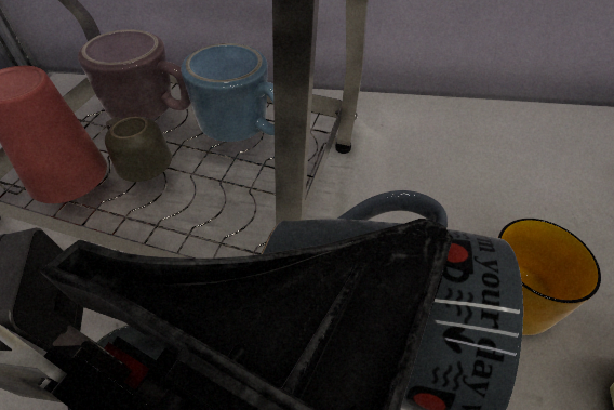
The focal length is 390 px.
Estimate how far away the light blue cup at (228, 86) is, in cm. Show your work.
Physical size ≈ 12.7 cm
Endpoints: (222, 43), (236, 141)
Size in the image = √((236 - 222)² + (141 - 43)²) = 99 px
Distance = focal length × physical size / size in the image = 390 × 12.7 / 99 = 50.0 cm
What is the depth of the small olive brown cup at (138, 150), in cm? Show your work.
Physical size ≈ 7.6 cm
Endpoints: (125, 117), (150, 179)
Size in the image = √((150 - 125)² + (179 - 117)²) = 67 px
Distance = focal length × physical size / size in the image = 390 × 7.6 / 67 = 44.2 cm
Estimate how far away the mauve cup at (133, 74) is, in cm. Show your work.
Physical size ≈ 10.6 cm
Endpoints: (91, 86), (174, 63)
Size in the image = √((174 - 91)² + (86 - 63)²) = 86 px
Distance = focal length × physical size / size in the image = 390 × 10.6 / 86 = 48.1 cm
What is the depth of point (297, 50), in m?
0.19
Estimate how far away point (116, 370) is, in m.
0.13
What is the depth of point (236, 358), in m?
0.10
